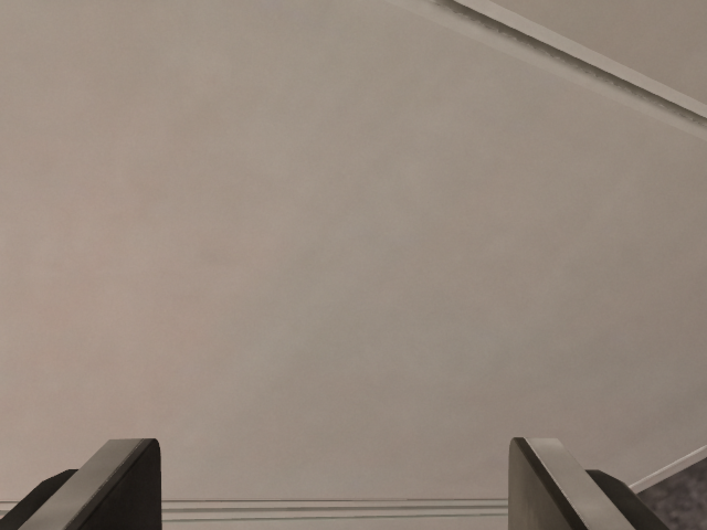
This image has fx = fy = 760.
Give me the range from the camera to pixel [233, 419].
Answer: 0.686 metres
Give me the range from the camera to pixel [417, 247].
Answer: 0.530 metres
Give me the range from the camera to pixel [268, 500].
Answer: 0.881 metres
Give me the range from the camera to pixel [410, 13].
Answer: 0.368 metres
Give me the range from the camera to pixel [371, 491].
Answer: 0.931 metres
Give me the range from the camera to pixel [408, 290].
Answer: 0.573 metres
